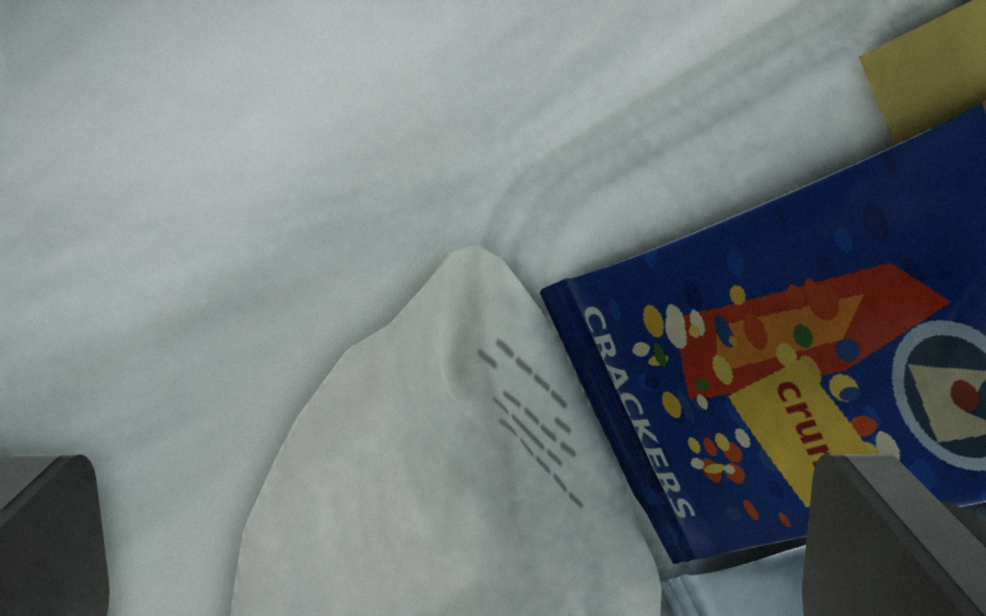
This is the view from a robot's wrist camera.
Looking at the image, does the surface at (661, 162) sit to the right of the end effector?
Yes.
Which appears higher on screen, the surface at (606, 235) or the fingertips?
In the photo, the surface at (606, 235) appears higher than the fingertips.
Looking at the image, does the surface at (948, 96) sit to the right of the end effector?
Yes.
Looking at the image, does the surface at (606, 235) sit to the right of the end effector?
Yes.
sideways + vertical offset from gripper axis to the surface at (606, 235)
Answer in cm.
It's 2.9 centimeters right and 1.1 centimeters up in the gripper's frame.
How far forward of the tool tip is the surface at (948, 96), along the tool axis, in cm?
Looks like 7.9 centimeters.
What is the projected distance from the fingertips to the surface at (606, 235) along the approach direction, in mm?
I'd say 112 millimeters.
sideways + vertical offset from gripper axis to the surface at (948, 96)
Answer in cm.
Shift 8.7 centimeters right and 4.3 centimeters up.
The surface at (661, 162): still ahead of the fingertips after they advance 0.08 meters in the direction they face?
Yes.
